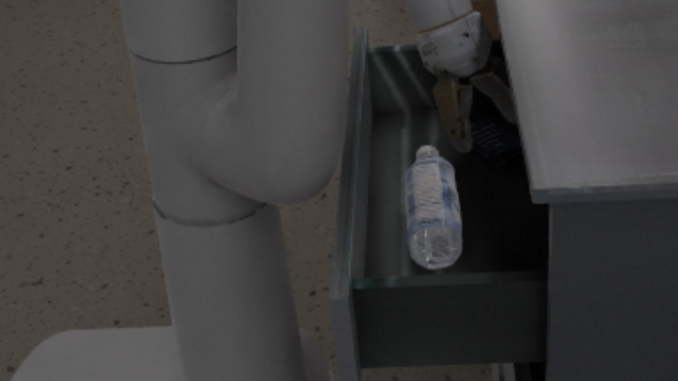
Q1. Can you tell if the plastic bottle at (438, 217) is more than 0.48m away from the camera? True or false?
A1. true

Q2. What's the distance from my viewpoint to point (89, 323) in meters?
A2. about 2.1m

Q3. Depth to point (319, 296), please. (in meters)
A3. about 2.1m

